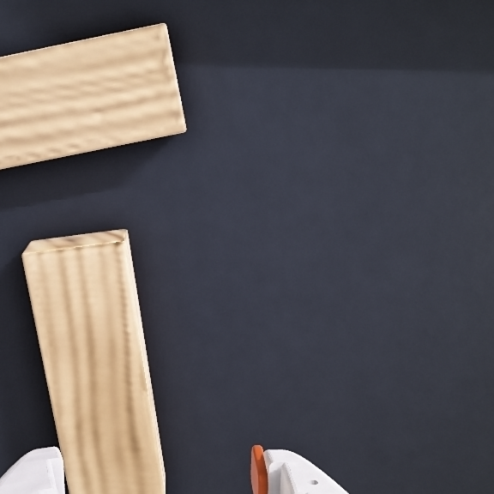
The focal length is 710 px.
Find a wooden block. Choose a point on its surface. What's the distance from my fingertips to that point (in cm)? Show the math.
Where the fingertips would meet: at (173, 458), depth ≈ 12.9 cm
Wooden block: at (91, 307), depth ≈ 15.2 cm
Ahead = object depth − fingertip depth = 15.2 − 12.9 = 2.3 cm
Right of the fingertips ≈ -1.8 cm
Down from the fingertips ≈ -2.6 cm
Total distance = √(ahead² + right² + down²) = √(2.3² + (-1.8)² + (-2.6)²) = 3.9 cm
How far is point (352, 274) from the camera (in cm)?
16.2
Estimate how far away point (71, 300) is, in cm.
15.2
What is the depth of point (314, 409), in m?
0.171
